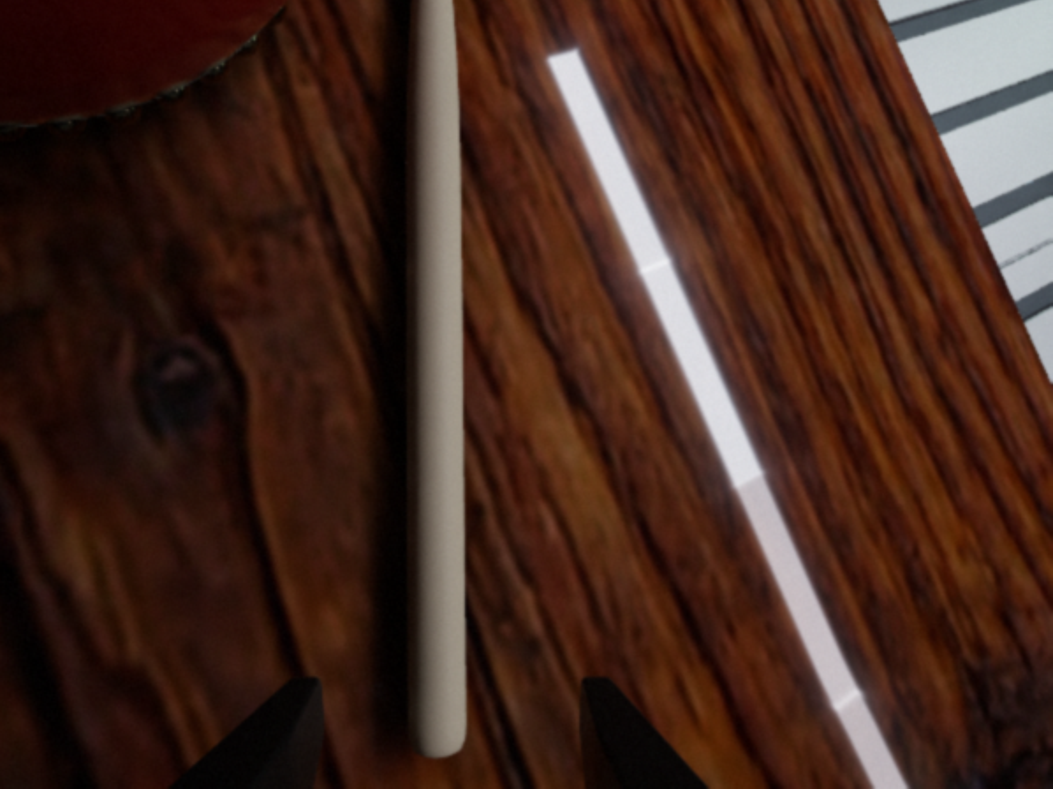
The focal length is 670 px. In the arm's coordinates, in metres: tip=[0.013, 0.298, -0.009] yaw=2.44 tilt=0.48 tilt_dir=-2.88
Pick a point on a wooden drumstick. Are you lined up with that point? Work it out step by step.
Wooden drumstick: pixel (437, 286)
Going straight down, the gripper lands at: (382, 605)
Gap right in the image ≈ 0.010 m
Gap up in the image ≈ 0.082 m
Image right, in the arm's axes = (cos(yaw), sin(yaw)) = (cos(2.44), sin(2.44)) = (-0.764, 0.645)
Image up, in the arm's axes = (-sin(yaw), cos(yaw)) = (-0.645, -0.764)
Move = gap right * image right + gap up * image up = 0.010 * (-0.764, 0.645) + 0.082 * (-0.645, -0.764) = (-0.061, -0.056) m
Goal = tip + move = (0.013, 0.298) + (-0.061, -0.056) = (-0.048, 0.242) m
Distance to move = sqrt((-0.061)^2 + (-0.056)^2) = 0.083 m
Lined up (within 0.02 m)? 0.083 >= 0.02, so no
